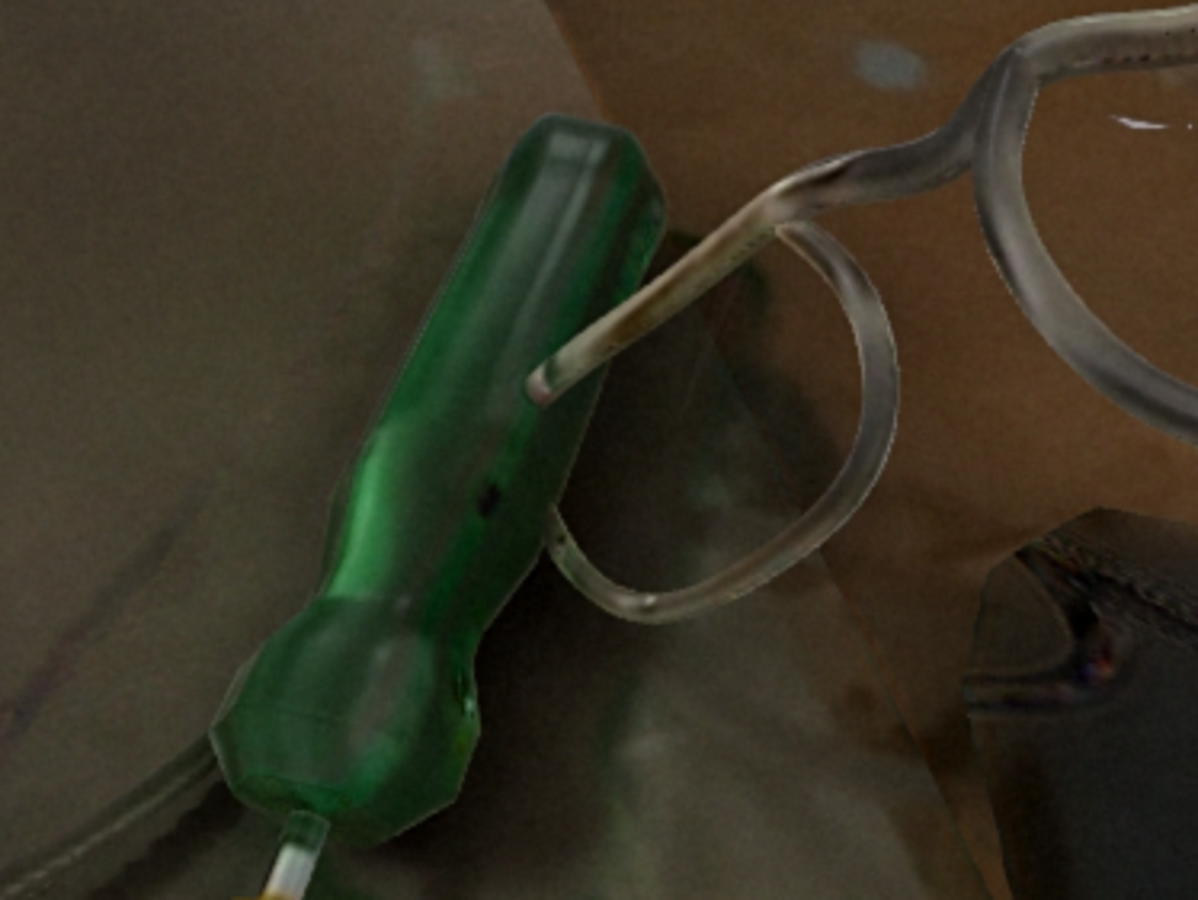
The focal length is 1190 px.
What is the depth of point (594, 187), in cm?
16.2
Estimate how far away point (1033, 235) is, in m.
0.091
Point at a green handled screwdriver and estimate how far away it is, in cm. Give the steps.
Pixel: (443, 526)
Edges: (250, 656), (467, 765)
Span in pixels = √((467 - 250)² + (765 - 656)²) = 243 px
Actual span ≈ 2.4 cm
Depth = focal length × actual span / span in pixels = 1190 × 2.4 / 243 = 11.8 cm
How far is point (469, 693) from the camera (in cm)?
12.7
